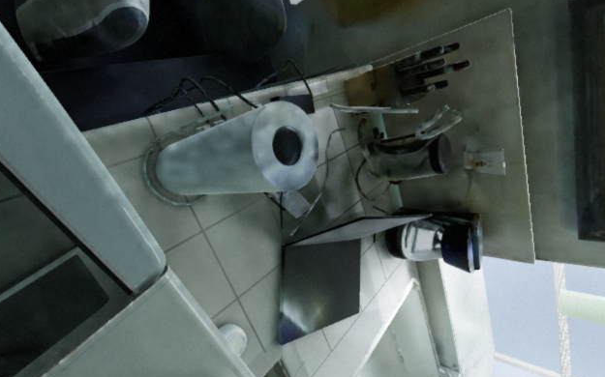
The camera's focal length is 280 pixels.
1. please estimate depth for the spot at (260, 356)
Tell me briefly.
The spot at (260, 356) sits 589 mm from the camera.
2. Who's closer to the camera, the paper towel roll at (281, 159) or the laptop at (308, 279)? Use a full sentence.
Between the paper towel roll at (281, 159) and the laptop at (308, 279), the one more in the foreground is the paper towel roll.
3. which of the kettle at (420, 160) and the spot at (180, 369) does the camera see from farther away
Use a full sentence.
Checking the kettle at (420, 160) against the spot at (180, 369), the farther from the camera turns out to be the kettle at (420, 160).
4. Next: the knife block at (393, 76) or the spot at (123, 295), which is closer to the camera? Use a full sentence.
Of the knife block at (393, 76) and the spot at (123, 295), nearest the camera position is the spot at (123, 295).
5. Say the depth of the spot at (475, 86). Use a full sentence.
The z-distance from the camera to the spot at (475, 86) is 729 mm.
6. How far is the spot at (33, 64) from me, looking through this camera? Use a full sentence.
The spot at (33, 64) lies at roughly 719 mm from the camera.
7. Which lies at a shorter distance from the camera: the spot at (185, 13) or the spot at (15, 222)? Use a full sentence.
Weighing the spot at (185, 13) against the spot at (15, 222) for camera distance, the nearer is the spot at (15, 222).
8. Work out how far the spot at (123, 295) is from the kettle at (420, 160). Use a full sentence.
As the crow flies, the spot at (123, 295) to the kettle at (420, 160) is 719 mm.
